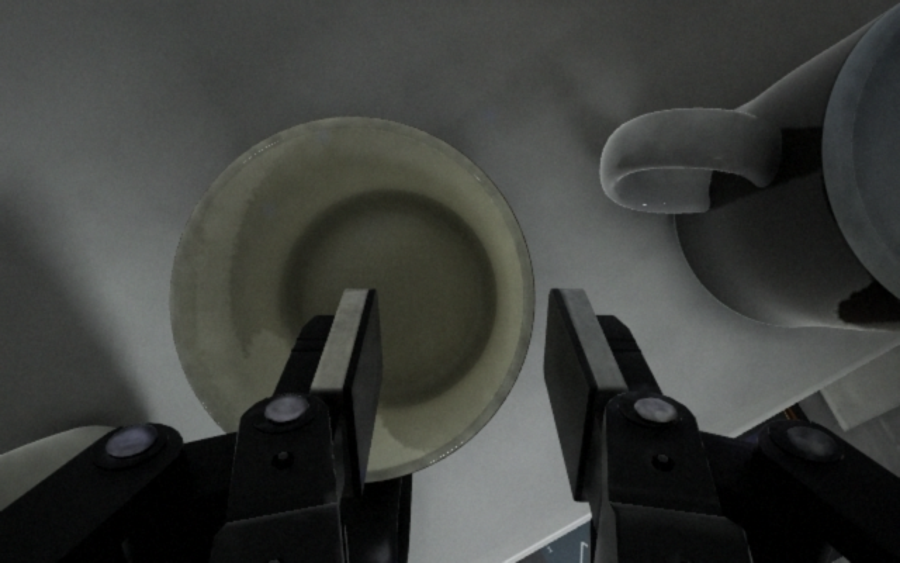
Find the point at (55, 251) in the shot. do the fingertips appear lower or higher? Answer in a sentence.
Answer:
The fingertips are lower in the shot.
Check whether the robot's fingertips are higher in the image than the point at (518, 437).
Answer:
Yes.
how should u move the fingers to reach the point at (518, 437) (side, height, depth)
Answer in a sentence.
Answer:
Shift 2.4 centimetres to the right, 9.3 centimetres down and 7.7 centimetres forward.
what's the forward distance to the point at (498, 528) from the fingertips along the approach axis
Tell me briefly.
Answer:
The point at (498, 528): 6.1 centimetres.
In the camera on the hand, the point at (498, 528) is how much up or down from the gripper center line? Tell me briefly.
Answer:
Should be 12.5 centimetres down.
